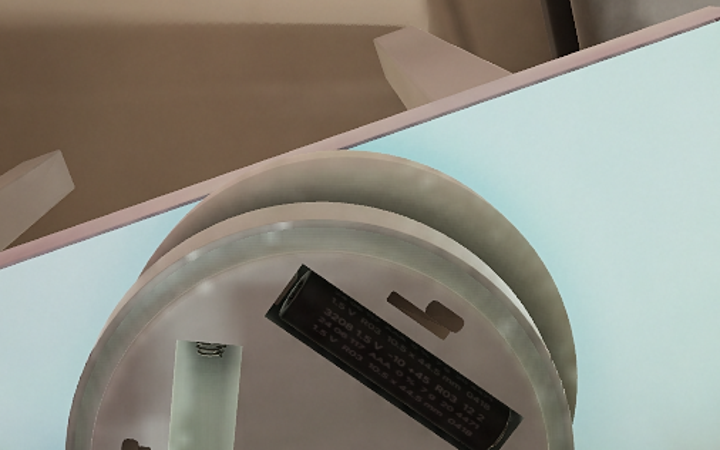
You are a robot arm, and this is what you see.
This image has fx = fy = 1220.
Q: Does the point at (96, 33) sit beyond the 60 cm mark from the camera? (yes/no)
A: Yes.
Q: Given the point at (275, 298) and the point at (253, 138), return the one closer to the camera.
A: Between the point at (275, 298) and the point at (253, 138), the lens is nearest to the point at (275, 298).
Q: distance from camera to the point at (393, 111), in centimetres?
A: From where the picture was taken, the point at (393, 111) is about 99.8 cm away.
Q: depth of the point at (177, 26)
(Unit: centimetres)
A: The distance between the lens and the point at (177, 26) is 97.8 cm.
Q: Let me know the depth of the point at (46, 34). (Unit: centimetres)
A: From the viewpoint of this photo, the point at (46, 34) is 97.5 cm away.
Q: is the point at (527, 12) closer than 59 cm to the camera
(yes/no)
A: No.
